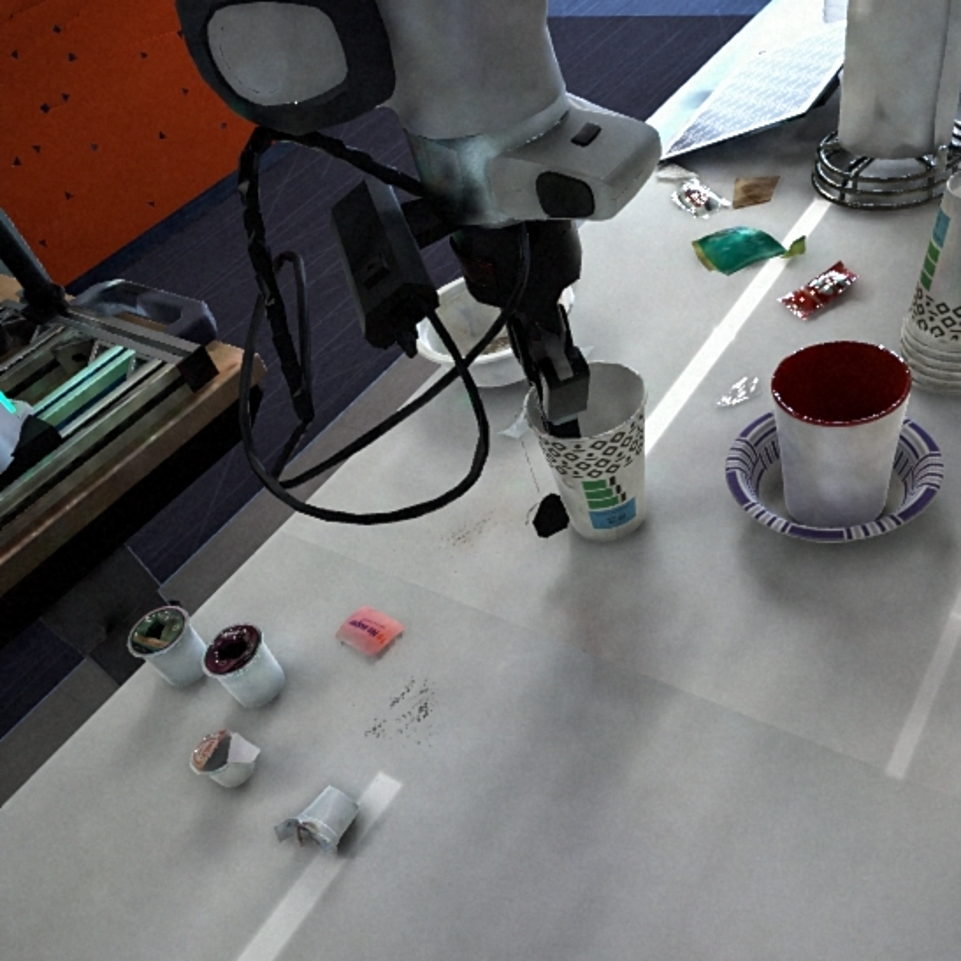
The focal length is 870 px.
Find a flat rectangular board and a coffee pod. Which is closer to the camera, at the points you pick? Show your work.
Flat rectangular board: pixel (798, 79), depth: about 103.5 cm
Coffee pod: pixel (169, 640), depth: about 63.2 cm
Depths: 63.2 < 103.5
Closer: coffee pod
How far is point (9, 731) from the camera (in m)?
1.83
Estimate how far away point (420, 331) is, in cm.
83.1
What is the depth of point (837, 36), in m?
1.09
